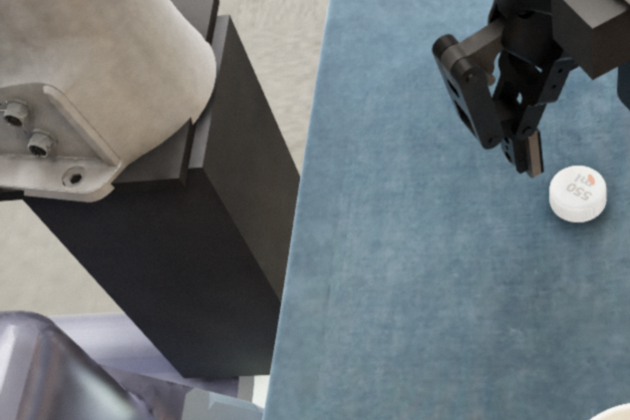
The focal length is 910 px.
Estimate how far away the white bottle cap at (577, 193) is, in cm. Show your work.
Real span ≈ 3.3 cm
Edges: (577, 165), (577, 222)
Span in the image = 222 - 165 = 57 px
Distance = focal length · real span / span in the image = 910 · 3.3 / 57 = 52.7 cm
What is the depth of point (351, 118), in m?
0.59
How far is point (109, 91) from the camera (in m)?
0.56
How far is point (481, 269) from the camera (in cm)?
51.4
